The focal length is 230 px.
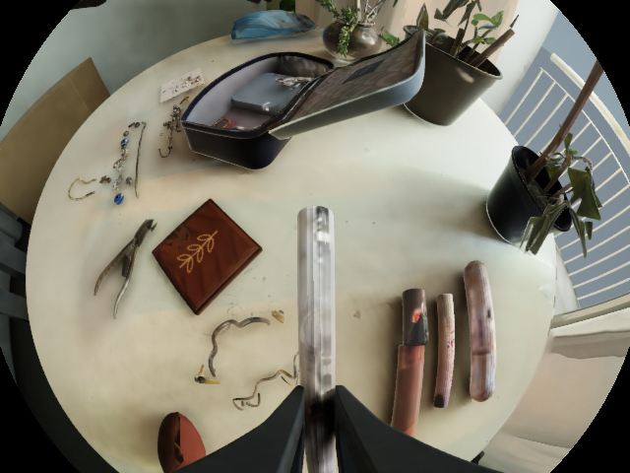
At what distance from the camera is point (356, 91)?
0.123 m

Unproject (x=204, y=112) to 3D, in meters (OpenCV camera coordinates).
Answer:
(-0.131, -0.146, 0.222)

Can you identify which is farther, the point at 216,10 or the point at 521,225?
the point at 216,10

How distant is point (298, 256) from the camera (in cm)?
8.8

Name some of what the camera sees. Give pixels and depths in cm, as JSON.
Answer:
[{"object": "open navy zip case", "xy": [259, 145], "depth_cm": 18.7}, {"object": "reddish lip gloss tube", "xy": [405, 403], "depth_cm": 12.2}, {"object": "clear makeup tube", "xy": [323, 325], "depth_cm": 7.5}, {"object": "potted plant", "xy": [519, 197], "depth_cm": 15.2}, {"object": "reddish-brown square case", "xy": [215, 263], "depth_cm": 16.9}]

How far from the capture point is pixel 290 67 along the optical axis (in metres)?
0.273

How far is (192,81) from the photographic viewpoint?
0.288 meters

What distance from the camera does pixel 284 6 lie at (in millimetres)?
602

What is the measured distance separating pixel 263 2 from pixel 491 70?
160.2 centimetres

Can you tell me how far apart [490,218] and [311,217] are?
229 mm

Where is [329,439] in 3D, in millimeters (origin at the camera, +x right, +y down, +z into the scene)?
(5, 73, 60)

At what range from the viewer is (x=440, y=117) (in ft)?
0.821

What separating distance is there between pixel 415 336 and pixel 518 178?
0.168 meters

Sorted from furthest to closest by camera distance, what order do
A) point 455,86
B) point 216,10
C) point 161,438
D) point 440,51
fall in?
point 216,10 > point 455,86 > point 440,51 > point 161,438

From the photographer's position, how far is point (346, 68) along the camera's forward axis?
222 millimetres

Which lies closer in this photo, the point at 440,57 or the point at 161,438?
the point at 161,438

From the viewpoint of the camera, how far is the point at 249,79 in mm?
262

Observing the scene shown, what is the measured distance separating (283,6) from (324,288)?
1.116 meters
